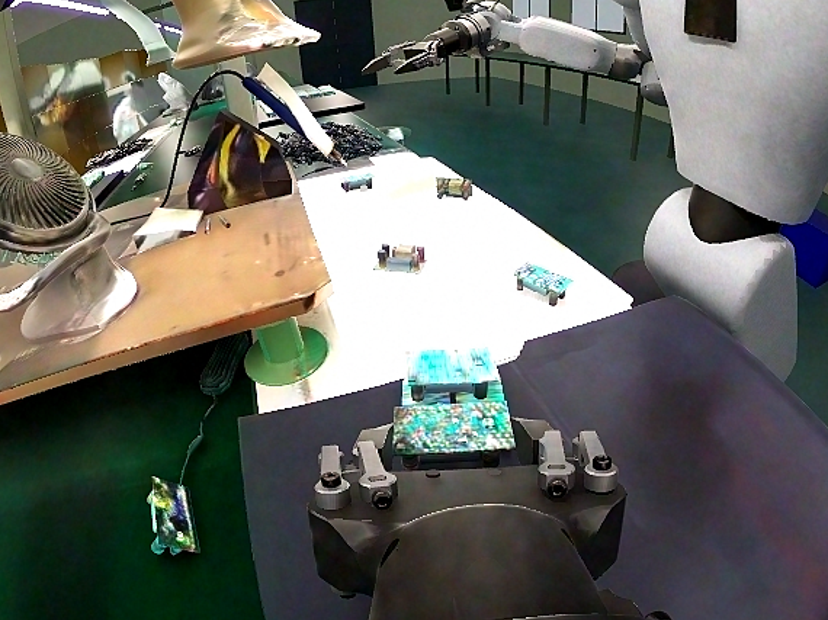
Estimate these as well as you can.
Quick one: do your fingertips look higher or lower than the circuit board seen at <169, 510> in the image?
The fingertips are higher in the image.
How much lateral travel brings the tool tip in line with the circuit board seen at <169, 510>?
About 0.200 m left, I think.
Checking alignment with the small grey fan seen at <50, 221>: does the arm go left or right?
I'm going with left.
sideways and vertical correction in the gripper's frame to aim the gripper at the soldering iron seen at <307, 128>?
The in-plane displacement from the gripper axis to the soldering iron seen at <307, 128> amounts to 0.167 m left and 0.287 m up.
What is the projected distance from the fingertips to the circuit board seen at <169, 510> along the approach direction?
Looks like 0.019 m.
